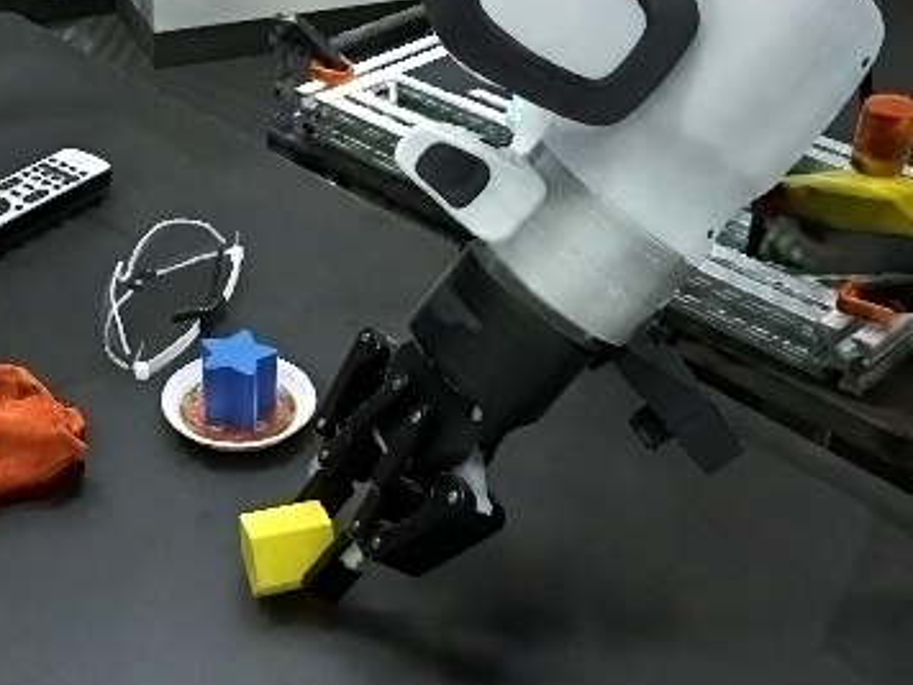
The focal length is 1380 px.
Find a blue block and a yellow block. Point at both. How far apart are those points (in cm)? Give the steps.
Blue block: pixel (239, 373), depth ≈ 74.7 cm
Yellow block: pixel (283, 558), depth ≈ 64.6 cm
Gap in the image plane ≈ 8.5 cm
Depth gap = 74.7 - 64.6 = 10.1 cm
Total distance = √(gap in the image plane² + depth gap²) = √(8.5² + 10.1²) = 13.2 cm
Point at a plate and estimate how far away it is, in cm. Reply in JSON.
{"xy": [188, 401], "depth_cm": 78.9}
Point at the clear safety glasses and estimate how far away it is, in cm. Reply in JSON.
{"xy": [160, 247], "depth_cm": 90.3}
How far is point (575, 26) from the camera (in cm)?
52.7
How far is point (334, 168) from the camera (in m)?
1.123
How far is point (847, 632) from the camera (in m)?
0.648
